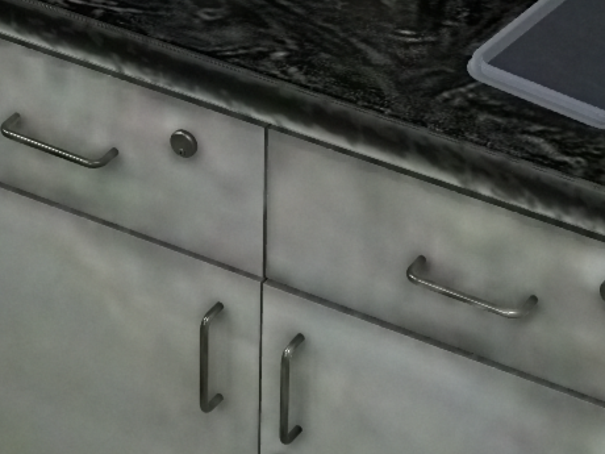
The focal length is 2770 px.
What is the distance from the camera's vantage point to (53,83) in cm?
237.3

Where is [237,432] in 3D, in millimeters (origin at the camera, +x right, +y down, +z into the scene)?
(-58, 184, 2471)

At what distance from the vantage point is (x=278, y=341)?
7.827 feet

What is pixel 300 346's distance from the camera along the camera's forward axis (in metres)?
2.375

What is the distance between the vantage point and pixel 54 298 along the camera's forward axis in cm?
250.6

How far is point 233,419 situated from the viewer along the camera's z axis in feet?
8.087

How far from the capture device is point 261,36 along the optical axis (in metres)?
2.283

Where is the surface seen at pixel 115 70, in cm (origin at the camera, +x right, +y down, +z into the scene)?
(-15.6, -13.1, 231.3)

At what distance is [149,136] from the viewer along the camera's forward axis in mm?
2345

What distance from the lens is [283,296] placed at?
2355mm

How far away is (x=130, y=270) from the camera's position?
2.436m
